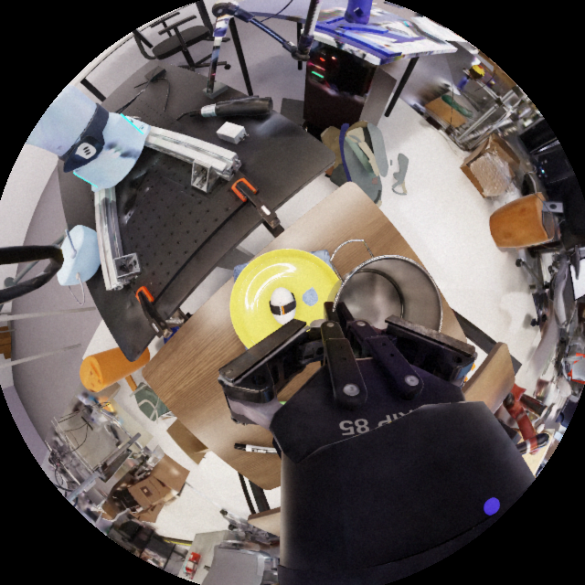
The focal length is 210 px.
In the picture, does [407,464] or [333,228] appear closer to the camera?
[407,464]

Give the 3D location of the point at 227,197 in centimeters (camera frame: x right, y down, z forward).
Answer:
(-11.1, -16.0, 32.2)

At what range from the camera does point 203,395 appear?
1.241 feet

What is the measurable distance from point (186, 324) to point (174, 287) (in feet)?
0.264

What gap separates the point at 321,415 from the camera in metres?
0.065

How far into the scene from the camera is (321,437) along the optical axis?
5.6 centimetres

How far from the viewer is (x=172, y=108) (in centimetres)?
33.5

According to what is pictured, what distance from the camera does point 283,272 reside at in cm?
34.0

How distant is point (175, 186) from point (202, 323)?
0.271 meters

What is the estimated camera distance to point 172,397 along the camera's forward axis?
0.381 meters

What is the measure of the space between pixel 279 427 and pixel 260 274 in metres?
0.294

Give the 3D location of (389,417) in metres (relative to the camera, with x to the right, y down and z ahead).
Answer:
(0.034, 0.044, 0.060)

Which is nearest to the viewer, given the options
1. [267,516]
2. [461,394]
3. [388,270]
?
[461,394]

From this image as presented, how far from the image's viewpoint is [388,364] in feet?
0.261

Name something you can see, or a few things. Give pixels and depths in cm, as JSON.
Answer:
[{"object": "white charger", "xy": [231, 133], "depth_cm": 30.9}, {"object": "black cylindrical handle", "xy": [230, 107], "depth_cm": 29.8}]

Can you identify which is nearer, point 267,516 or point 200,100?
point 267,516

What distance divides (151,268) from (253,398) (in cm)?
36.5

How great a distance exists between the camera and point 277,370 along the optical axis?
0.102 metres
